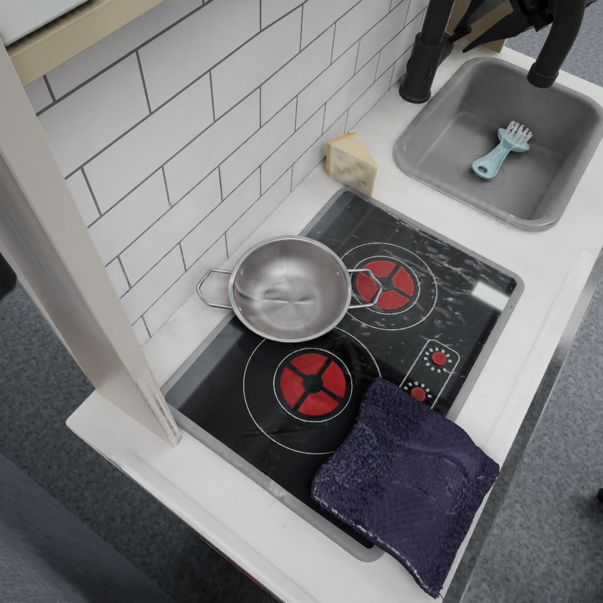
The silver metal container has a depth from the camera of 0.43 m.
In camera coordinates, the yellow cheese has a depth of 0.49 m.
A straight line from the light blue brush near x=509, y=138 to the yellow cheese near x=345, y=158 would be 0.27 m long.
